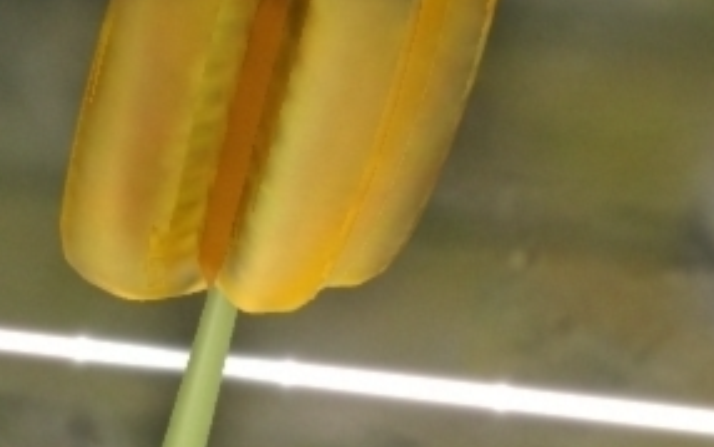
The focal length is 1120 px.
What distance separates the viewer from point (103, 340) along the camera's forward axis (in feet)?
0.773

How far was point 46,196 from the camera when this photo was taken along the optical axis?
8.67 inches

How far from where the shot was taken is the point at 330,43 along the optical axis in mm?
142

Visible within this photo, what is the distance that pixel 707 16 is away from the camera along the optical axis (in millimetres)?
186

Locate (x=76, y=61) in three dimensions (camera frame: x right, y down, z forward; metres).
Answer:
(-0.051, -0.030, 0.205)

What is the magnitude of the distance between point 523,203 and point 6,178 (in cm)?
10.0

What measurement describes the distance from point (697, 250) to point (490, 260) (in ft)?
0.126

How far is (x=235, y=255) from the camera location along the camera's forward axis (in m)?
0.172

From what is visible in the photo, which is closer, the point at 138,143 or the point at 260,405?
the point at 138,143

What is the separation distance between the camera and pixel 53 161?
0.709 feet

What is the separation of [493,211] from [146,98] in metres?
0.083

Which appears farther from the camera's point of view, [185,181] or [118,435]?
[118,435]

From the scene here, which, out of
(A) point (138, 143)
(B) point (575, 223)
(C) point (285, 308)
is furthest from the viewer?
(B) point (575, 223)

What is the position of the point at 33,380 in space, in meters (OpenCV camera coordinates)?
(-0.070, 0.034, 0.244)

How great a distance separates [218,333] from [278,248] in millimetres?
44

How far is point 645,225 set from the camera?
0.676ft

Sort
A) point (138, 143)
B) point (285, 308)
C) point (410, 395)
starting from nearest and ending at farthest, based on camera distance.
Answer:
point (138, 143) < point (285, 308) < point (410, 395)

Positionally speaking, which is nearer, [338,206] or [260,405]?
[338,206]

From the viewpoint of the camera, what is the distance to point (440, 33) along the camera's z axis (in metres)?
0.159

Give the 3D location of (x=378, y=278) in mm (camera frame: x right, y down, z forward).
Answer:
(4, 11, 219)

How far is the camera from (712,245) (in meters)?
0.206

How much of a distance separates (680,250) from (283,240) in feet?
0.276

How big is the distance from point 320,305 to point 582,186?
0.057 metres
